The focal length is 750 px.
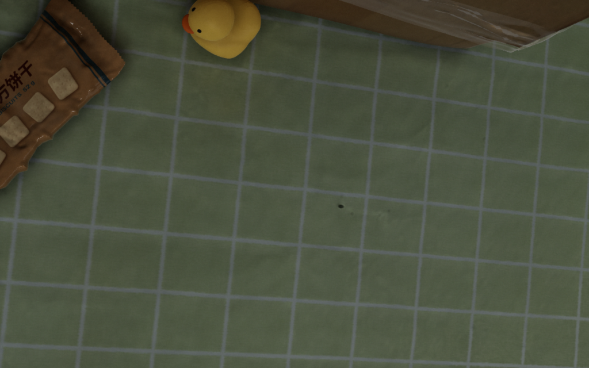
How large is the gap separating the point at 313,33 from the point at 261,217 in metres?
0.14

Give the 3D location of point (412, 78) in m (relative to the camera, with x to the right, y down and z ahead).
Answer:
(0.088, -0.079, 0.567)

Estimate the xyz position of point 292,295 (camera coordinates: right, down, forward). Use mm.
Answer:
(-1, 79, 536)

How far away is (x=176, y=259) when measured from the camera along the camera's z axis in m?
0.51

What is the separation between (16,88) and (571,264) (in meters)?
0.43

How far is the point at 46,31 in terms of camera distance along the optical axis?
474 mm

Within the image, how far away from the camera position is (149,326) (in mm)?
506

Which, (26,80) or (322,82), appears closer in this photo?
(26,80)

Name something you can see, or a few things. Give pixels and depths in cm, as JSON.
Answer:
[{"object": "yellow rubber duck", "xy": [225, 20], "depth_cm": 48.5}]

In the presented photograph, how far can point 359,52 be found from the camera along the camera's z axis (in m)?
0.55

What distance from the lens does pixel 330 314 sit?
544 millimetres

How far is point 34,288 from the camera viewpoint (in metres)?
0.48

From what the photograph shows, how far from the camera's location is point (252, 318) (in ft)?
1.73

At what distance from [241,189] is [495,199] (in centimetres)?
20.2

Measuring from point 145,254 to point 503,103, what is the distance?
0.977 ft

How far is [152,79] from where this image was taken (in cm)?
50.8

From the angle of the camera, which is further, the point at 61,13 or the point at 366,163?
the point at 366,163

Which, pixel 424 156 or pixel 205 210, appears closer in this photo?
pixel 205 210
